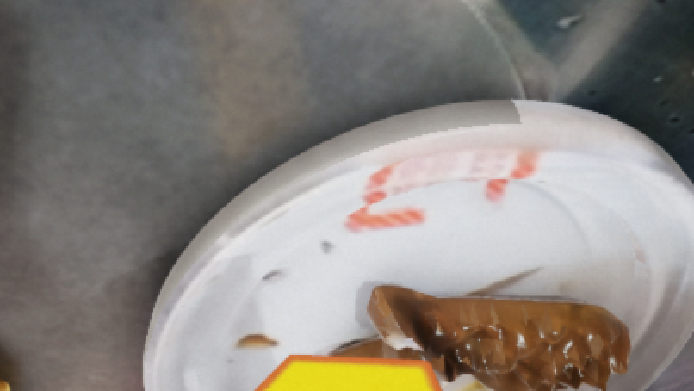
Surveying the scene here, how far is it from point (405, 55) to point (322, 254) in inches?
2.25

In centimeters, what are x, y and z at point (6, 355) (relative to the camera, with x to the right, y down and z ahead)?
(-9.2, 4.3, 17.6)

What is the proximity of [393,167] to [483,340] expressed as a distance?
0.210ft

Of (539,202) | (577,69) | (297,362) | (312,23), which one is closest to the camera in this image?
(297,362)

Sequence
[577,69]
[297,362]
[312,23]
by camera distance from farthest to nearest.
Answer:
[577,69], [312,23], [297,362]

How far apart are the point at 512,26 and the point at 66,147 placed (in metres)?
0.101

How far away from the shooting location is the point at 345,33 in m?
0.138

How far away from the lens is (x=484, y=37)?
14.6 cm

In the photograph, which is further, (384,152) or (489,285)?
(489,285)

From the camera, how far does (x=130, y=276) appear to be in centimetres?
16.8

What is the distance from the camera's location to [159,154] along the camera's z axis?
147 millimetres

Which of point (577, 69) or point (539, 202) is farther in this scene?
point (539, 202)

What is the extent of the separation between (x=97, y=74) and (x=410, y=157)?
6.9 cm

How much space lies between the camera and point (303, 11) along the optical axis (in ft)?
0.436

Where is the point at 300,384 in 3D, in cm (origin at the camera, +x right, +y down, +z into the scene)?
(-0.6, 2.6, 8.9)

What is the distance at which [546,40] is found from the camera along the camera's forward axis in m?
0.150

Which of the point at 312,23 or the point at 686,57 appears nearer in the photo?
the point at 312,23

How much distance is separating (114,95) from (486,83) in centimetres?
8.3

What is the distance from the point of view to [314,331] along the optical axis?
191 mm

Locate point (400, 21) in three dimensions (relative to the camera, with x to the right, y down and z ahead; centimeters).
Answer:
(1.1, -3.7, 13.9)

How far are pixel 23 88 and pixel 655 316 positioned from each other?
19.4cm

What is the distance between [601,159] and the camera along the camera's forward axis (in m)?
0.163

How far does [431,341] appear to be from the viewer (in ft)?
0.587
